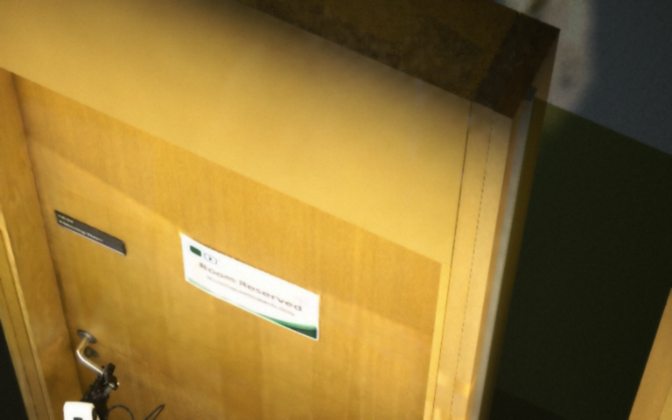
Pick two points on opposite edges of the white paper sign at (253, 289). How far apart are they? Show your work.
Physical span ~ 29.6 cm
Edges: (183, 258), (318, 319)
Span in pixels = sqrt((318 - 183)**2 + (319 - 258)**2) = 148 px
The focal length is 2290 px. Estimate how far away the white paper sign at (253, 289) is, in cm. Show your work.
Distance from the camera = focal length * physical span / span in pixels = 2290 * 29.6 / 148 = 458.0 cm
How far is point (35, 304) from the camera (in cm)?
484.8
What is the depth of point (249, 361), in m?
4.796
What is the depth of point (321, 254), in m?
4.187
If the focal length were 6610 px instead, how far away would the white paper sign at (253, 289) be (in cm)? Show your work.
Distance from the camera = focal length * physical span / span in pixels = 6610 * 29.6 / 148 = 1322.0 cm
